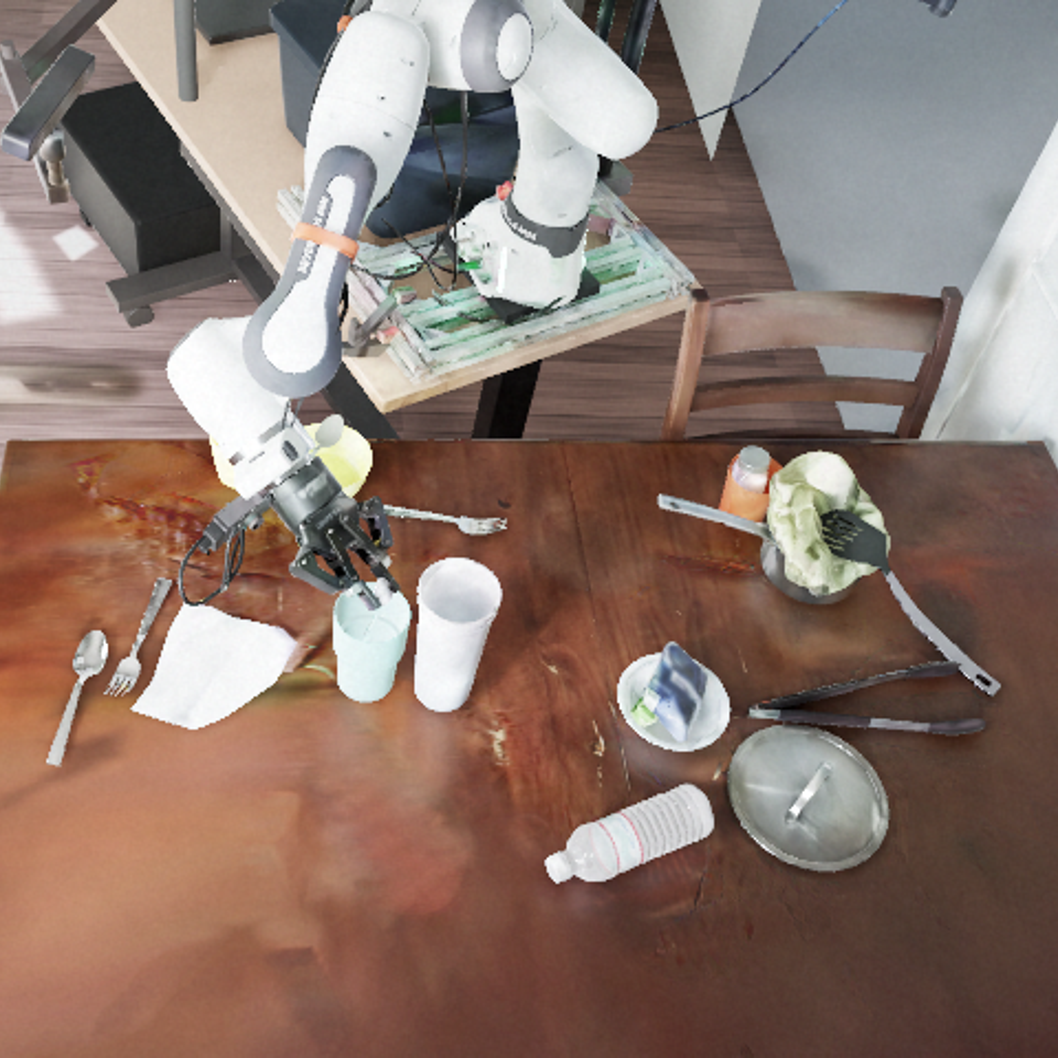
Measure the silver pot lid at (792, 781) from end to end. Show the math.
Actual span: about 19.2 cm
Edge pixels: (749, 738), (868, 857)
Span in pixels = sqrt((868 - 749)^2 + (857 - 738)^2) = 168 px
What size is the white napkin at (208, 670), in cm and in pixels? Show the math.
Actual span: about 13.0 cm
Edge pixels: (163, 648), (258, 694)
Span in pixels = sqrt((258 - 163)^2 + (694 - 648)^2) = 106 px
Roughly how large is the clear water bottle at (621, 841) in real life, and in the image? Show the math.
Actual span: about 17.4 cm
Edge pixels: (568, 863), (709, 805)
Span in pixels = sqrt((709 - 568)^2 + (863 - 805)^2) = 152 px
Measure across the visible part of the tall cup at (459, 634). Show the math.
Actual span: about 7.7 cm
Edge pixels: (418, 633), (487, 636)
Span in pixels = sqrt((487 - 418)^2 + (636 - 633)^2) = 69 px
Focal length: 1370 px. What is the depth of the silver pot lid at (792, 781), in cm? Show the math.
Depth = focal length * actual span / span in pixels = 1370 * 19.2 / 168 = 156.6 cm
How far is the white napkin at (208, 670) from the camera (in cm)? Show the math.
Depth = focal length * actual span / span in pixels = 1370 * 13.0 / 106 = 168.0 cm
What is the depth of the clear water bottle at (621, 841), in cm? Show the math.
Depth = focal length * actual span / span in pixels = 1370 * 17.4 / 152 = 156.8 cm
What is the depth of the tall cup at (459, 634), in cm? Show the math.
Depth = focal length * actual span / span in pixels = 1370 * 7.7 / 69 = 152.9 cm
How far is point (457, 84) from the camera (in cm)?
151.4
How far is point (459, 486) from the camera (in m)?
1.870
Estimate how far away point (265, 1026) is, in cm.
138.3
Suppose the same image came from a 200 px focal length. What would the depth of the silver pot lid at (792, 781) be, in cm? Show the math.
Depth = focal length * actual span / span in pixels = 200 * 19.2 / 168 = 22.9 cm
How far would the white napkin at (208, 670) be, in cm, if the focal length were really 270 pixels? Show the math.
Depth = focal length * actual span / span in pixels = 270 * 13.0 / 106 = 33.1 cm
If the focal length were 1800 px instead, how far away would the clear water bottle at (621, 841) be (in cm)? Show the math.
Depth = focal length * actual span / span in pixels = 1800 * 17.4 / 152 = 206.1 cm
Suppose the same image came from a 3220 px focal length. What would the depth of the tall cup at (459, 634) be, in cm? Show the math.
Depth = focal length * actual span / span in pixels = 3220 * 7.7 / 69 = 359.3 cm
